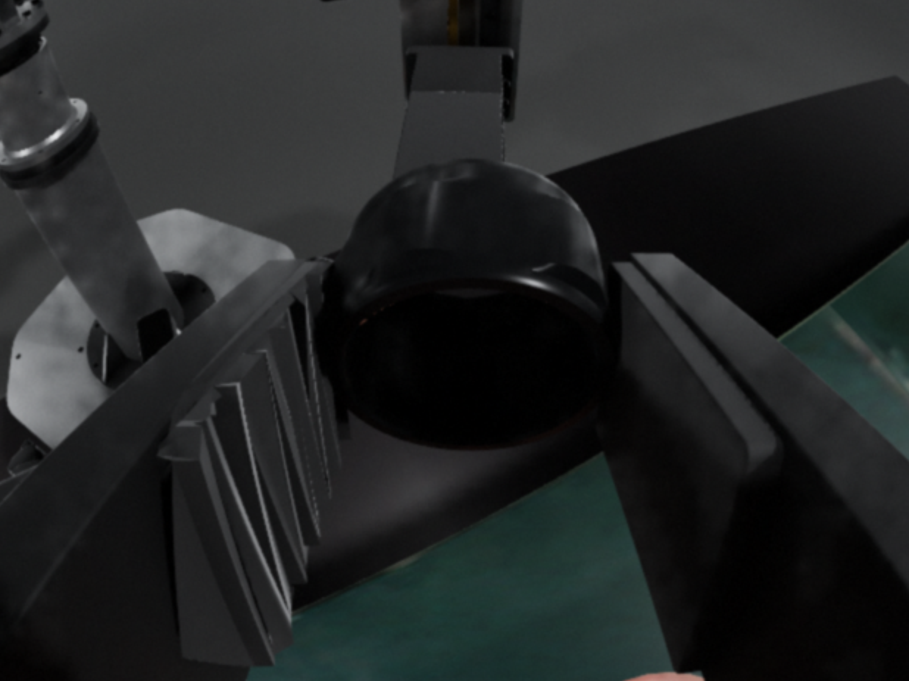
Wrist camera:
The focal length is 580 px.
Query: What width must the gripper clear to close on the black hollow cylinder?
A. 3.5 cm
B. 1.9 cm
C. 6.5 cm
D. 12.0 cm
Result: A. 3.5 cm
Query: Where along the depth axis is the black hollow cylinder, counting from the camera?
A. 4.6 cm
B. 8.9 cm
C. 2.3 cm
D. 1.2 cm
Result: B. 8.9 cm
